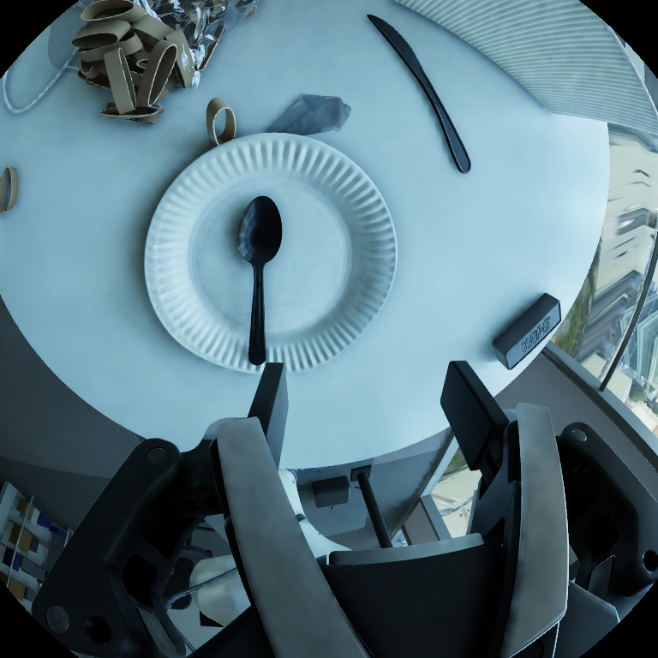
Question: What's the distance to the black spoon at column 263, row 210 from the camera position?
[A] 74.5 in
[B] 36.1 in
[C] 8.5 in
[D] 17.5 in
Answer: C

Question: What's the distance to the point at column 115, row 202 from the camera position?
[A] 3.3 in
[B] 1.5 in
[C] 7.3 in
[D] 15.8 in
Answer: C

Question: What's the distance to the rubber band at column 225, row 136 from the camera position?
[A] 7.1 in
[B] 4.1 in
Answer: A

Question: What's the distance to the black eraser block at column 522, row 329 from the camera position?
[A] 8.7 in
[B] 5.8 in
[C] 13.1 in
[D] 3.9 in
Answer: C

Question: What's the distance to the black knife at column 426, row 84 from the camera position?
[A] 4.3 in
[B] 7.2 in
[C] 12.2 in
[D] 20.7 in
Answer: B

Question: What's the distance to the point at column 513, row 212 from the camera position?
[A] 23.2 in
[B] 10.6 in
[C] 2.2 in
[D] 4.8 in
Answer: B

